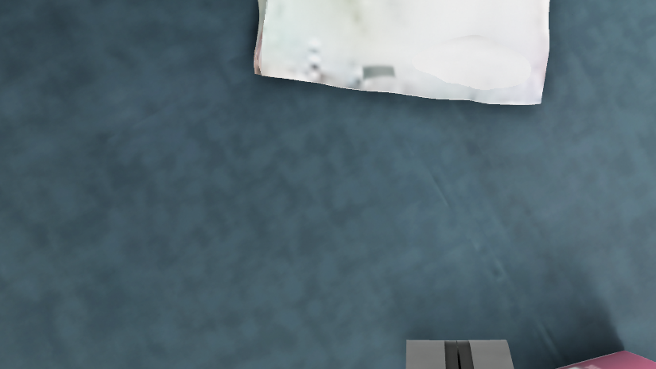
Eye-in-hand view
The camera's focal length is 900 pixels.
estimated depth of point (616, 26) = 11 in.
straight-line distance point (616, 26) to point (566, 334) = 4 in.
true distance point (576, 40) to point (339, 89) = 3 in.
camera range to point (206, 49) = 11 in.
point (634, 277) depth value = 11 in.
